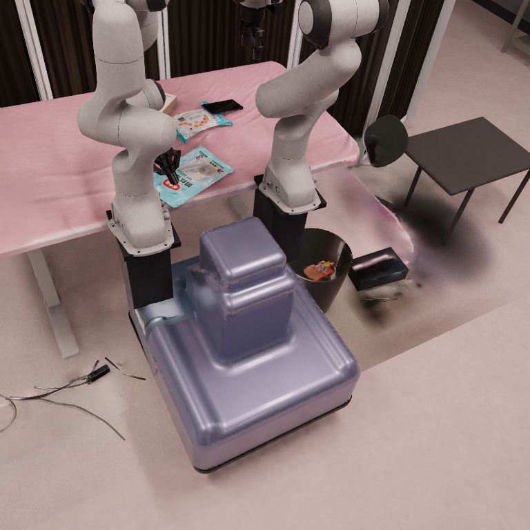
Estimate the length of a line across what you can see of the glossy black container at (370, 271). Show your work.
Real size ≈ 26.8 cm
Edge pixels: (350, 278), (402, 261)
Size in the image = √((402 − 350)² + (278 − 261)²) = 55 px
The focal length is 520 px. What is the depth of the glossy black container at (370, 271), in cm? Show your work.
Distance from the camera = focal length × real size / size in the image = 520 × 26.8 / 55 = 253.4 cm
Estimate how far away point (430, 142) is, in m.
2.549
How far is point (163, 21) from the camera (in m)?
2.418
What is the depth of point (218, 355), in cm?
169.5
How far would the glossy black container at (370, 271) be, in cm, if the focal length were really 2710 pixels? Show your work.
Distance from the camera = focal length × real size / size in the image = 2710 × 26.8 / 55 = 1320.5 cm
